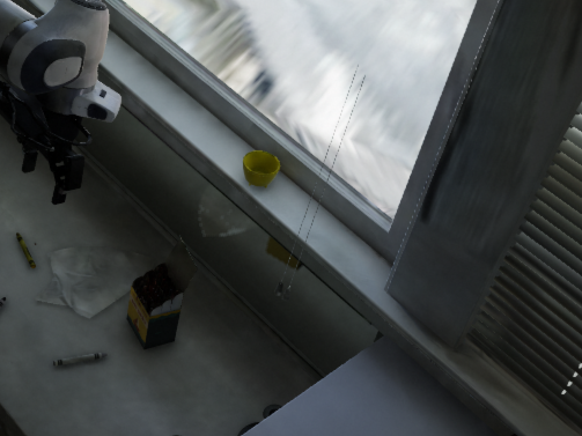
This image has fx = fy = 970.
**what depth is point (68,72) at
Give it in cm. Leave out the unit.**
138

**Looking at this photo, what's the depth of point (27,331) (cm)? Leave out the unit.**
160

**Given point (21,52) and point (26,347), return the one closer to the camera.**
point (21,52)

**From this vantage point, how far off is the yellow cup at (255,170) (cm)? Leave out the unit.**
157

**How far does the white tissue at (90,287) lie from the point of view of this shot (cm)? Leave out the unit.**
170

